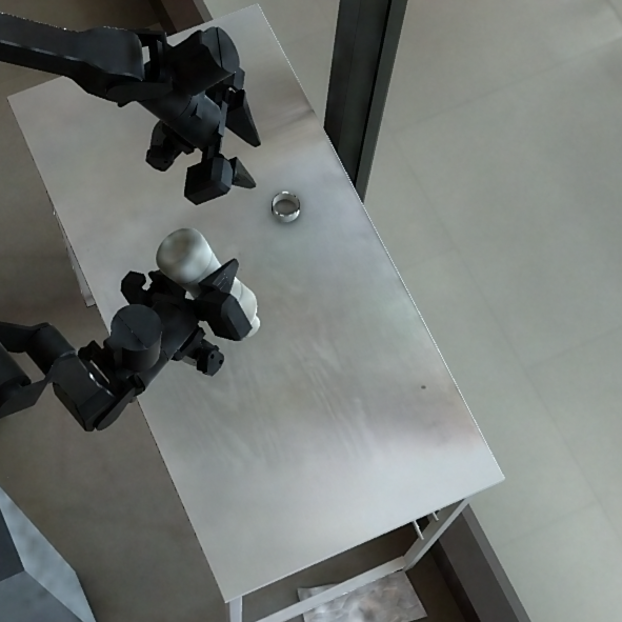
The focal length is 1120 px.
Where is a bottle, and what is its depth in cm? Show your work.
Pixel: (183, 251)
Edge pixels: (164, 239), (208, 274)
Span in pixels = √((208 − 164)² + (274 − 239)²) = 56 px
True span ≈ 6.9 cm
Depth = focal length × true span / span in pixels = 1120 × 6.9 / 56 = 138.0 cm
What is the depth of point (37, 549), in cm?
162.3
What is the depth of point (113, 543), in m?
2.18
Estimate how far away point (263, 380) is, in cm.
149.6
